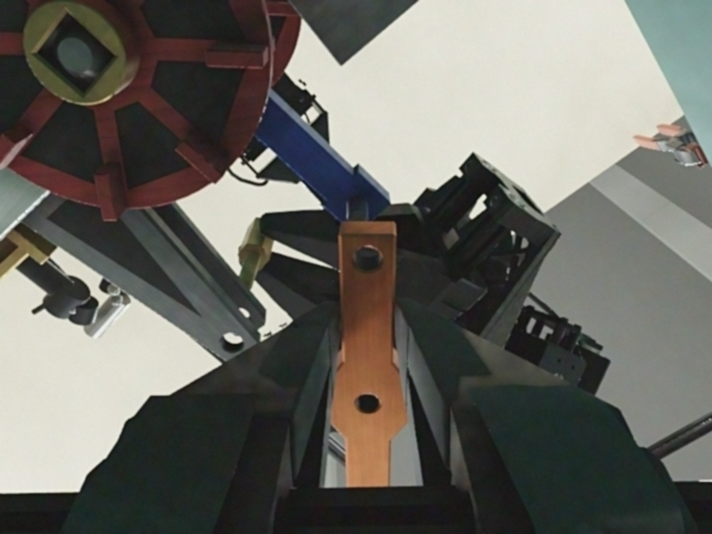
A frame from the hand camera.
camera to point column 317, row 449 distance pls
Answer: 4.8 in
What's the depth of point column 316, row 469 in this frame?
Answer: 4.6 in
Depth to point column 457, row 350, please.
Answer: 4.3 in
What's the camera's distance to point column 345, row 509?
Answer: 3.1 in
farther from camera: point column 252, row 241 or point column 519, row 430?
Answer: Point column 252, row 241
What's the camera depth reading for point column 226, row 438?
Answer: 3.0 in
